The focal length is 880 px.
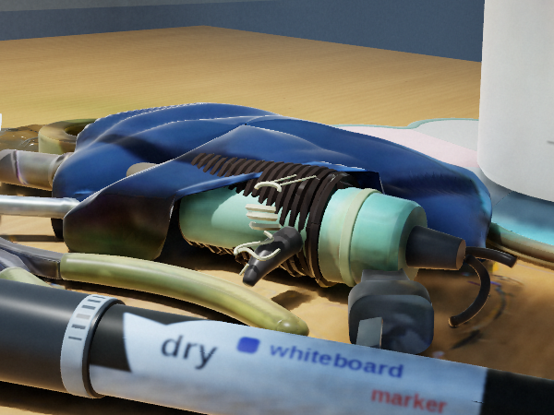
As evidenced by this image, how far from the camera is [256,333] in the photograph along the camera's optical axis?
0.166 m

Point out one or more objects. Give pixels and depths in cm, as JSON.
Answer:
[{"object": "dark blue cloth", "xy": [104, 158], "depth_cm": 27.1}, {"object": "green handled cutters", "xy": [162, 280], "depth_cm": 22.1}]

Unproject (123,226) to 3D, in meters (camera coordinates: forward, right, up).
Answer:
(0.240, -0.042, -0.005)

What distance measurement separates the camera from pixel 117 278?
8.86 inches

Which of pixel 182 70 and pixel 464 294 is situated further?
pixel 182 70

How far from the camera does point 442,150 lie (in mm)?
383

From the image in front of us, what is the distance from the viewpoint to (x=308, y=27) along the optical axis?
1099 millimetres

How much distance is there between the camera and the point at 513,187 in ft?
1.066

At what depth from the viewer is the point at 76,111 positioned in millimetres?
448

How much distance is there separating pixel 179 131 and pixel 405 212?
90 millimetres

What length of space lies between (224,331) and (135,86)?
0.383 meters

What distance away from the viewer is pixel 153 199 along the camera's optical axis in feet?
0.786

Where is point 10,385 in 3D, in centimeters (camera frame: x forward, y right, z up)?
(18.0, -5.4, -3.6)

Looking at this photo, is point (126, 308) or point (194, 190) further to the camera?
point (194, 190)

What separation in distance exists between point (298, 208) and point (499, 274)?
68 mm

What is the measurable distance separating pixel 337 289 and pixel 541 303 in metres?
0.056

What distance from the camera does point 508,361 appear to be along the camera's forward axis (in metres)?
0.203

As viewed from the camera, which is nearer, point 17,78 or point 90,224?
point 90,224
